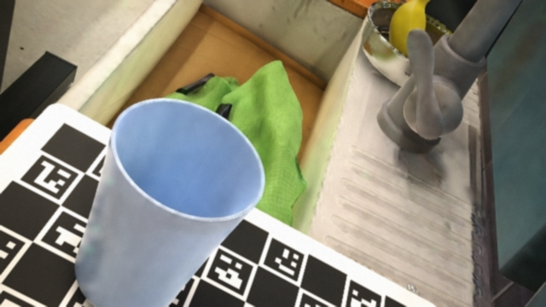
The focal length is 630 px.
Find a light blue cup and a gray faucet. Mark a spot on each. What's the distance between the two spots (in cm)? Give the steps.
Light blue cup: at (157, 216), depth ≈ 17.4 cm
Gray faucet: at (491, 20), depth ≈ 39.5 cm
Offset in the image plane ≈ 19.6 cm
Depth offset = 39.5 - 17.4 = 22.1 cm
Distance = sqrt(offset in the image plane^2 + depth offset^2) = sqrt(19.6^2 + 22.1^2) = 29.5 cm
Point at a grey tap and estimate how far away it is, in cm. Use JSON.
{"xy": [440, 112], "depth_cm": 39.5}
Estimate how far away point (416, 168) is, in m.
0.439
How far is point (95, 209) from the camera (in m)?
0.196
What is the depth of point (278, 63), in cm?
53.6
